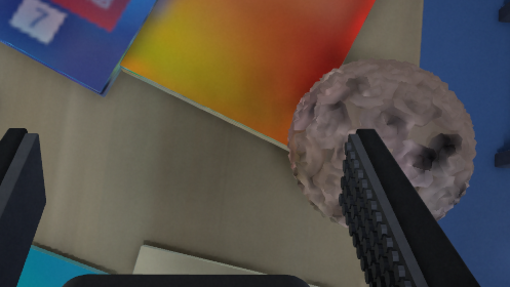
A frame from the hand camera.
<question>How far is the spot at (335, 78) from me, looking through this camera (millimeters)?</question>
<answer>431 millimeters</answer>
<question>pointing line of jaws within 50 millimeters of the spot at (335, 78)
Write 1 for yes and 0 for no.</question>
<answer>0</answer>
<question>How much more must the gripper move forward for its fingers to be level with the spot at (35, 2) (millimeters)?</question>
<answer>399 millimeters</answer>
